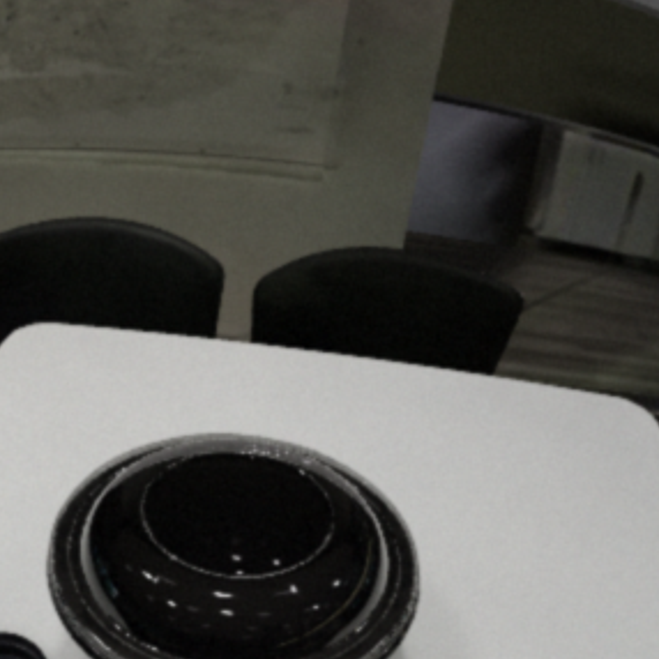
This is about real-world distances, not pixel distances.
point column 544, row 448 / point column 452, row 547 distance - 244 millimeters
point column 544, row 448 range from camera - 792 millimeters
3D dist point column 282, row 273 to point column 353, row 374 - 232 millimeters
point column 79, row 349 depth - 843 millimeters
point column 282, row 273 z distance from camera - 1033 millimeters
